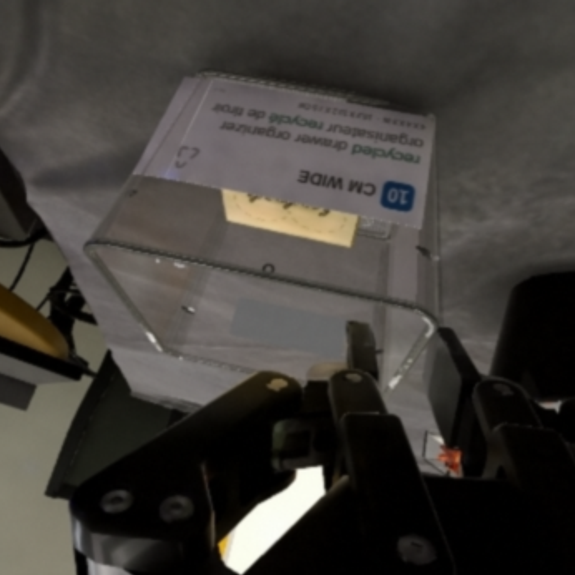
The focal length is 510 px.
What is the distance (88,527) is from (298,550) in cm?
3.2

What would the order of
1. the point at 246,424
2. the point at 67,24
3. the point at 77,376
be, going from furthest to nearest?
the point at 77,376
the point at 67,24
the point at 246,424

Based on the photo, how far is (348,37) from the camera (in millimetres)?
157

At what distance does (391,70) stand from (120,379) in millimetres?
1375

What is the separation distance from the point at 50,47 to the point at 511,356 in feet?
0.728

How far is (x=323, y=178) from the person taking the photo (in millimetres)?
149

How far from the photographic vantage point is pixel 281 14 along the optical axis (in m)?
0.155

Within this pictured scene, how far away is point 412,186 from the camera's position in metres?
0.148

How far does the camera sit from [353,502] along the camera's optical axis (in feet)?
0.279

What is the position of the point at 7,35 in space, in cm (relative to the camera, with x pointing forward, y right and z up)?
(18.2, -9.6, 8.6)

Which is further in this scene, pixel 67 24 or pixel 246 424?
pixel 67 24

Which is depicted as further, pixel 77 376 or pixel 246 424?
pixel 77 376

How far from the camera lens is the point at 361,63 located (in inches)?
6.39

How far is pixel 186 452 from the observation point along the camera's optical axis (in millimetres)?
93

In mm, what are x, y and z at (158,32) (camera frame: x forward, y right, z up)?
(171, -42, 82)

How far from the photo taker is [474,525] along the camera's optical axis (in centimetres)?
8.3

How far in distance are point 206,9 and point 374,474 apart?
0.143 metres
